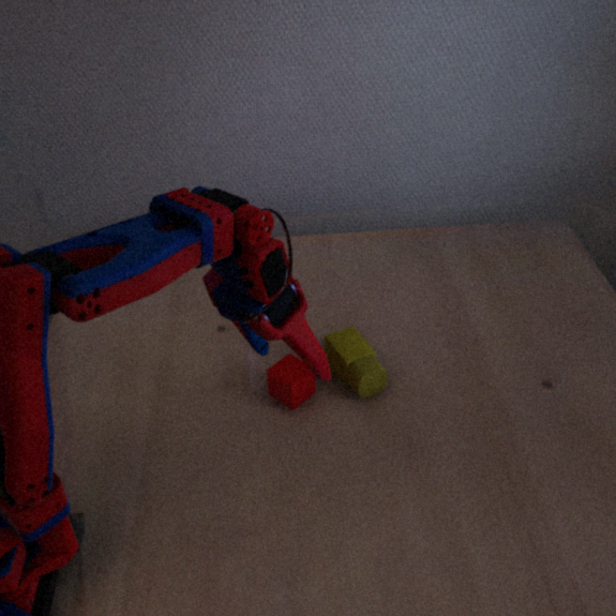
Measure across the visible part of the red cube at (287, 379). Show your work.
True span ≈ 4.3 cm
Edges: (275, 364), (305, 401)
Apparent span = √((305 − 275)² + (401 − 364)²) = 48 px
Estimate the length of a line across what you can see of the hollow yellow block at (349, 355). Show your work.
True span ≈ 6.8 cm
Edges: (331, 333), (378, 391)
Apparent span = √((378 − 331)² + (391 − 333)²) = 75 px
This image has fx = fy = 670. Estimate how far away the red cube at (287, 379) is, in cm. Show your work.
Depth = focal length × true span ÷ apparent span = 670 × 4.3 ÷ 48 = 60.0 cm
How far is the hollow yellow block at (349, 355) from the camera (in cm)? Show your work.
Depth = focal length × true span ÷ apparent span = 670 × 6.8 ÷ 75 = 60.7 cm
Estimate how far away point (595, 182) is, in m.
0.83
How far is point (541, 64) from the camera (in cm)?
73.8
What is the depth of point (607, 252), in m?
0.89
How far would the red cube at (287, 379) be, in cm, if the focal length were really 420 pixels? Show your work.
Depth = focal length × true span ÷ apparent span = 420 × 4.3 ÷ 48 = 37.6 cm
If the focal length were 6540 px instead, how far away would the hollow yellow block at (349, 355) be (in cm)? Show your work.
Depth = focal length × true span ÷ apparent span = 6540 × 6.8 ÷ 75 = 593.0 cm
